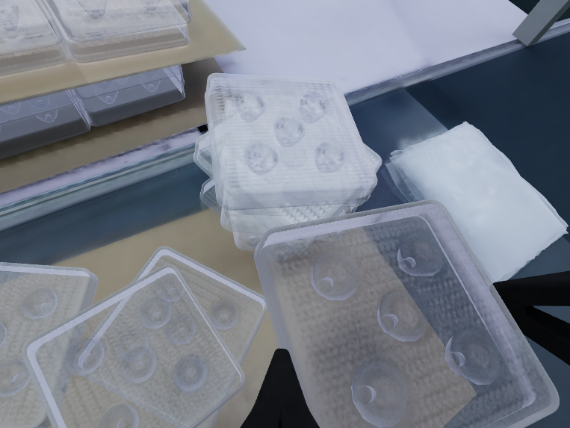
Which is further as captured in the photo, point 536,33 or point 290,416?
point 536,33

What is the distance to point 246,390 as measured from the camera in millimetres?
239

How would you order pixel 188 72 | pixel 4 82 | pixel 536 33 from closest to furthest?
pixel 4 82, pixel 188 72, pixel 536 33

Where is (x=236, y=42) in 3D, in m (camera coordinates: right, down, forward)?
(-0.049, -0.172, 0.325)

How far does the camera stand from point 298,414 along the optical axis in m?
0.087

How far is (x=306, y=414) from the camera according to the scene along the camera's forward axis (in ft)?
0.287

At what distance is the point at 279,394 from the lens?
0.314 ft

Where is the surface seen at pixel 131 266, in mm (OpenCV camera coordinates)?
(-126, 43, 266)

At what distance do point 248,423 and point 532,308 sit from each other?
136mm

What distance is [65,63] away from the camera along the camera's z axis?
10.29 inches

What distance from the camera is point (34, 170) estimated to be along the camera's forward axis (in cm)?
28.5

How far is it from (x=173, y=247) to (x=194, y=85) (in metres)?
0.202

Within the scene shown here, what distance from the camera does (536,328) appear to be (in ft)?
0.459

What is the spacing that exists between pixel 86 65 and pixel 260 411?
29.4 cm

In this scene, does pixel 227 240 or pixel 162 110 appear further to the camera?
pixel 162 110

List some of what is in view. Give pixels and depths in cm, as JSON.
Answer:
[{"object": "clear plastic tray", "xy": [181, 356], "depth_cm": 21.1}]

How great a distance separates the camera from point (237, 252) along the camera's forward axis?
0.292 meters

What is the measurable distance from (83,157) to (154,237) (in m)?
0.106
